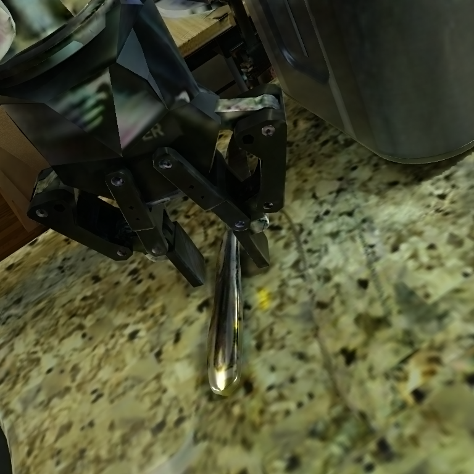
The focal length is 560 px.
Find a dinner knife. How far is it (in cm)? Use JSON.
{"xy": [221, 337], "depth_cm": 29.4}
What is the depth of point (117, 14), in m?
0.191
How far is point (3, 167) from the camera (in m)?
1.973
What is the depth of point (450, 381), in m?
0.237
